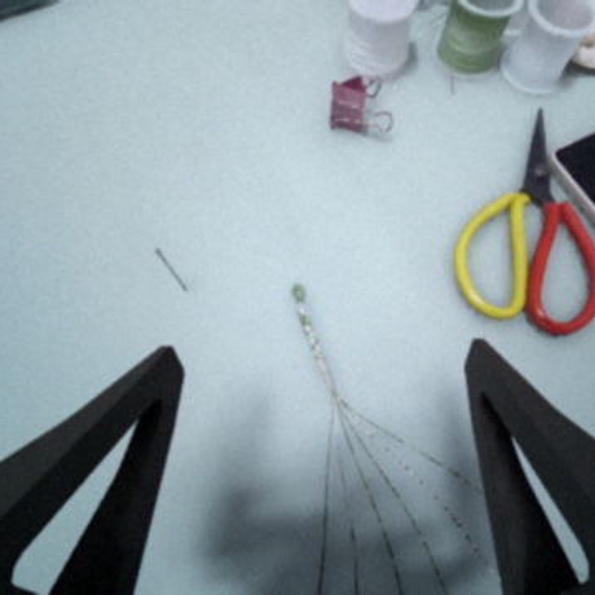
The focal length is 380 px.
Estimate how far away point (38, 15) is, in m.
0.277
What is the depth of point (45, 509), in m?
0.069
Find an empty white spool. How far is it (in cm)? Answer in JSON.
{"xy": [567, 27], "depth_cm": 26.8}
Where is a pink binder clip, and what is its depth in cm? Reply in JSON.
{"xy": [351, 118], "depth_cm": 24.9}
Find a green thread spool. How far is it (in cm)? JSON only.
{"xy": [471, 19], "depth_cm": 24.7}
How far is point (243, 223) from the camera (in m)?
0.231
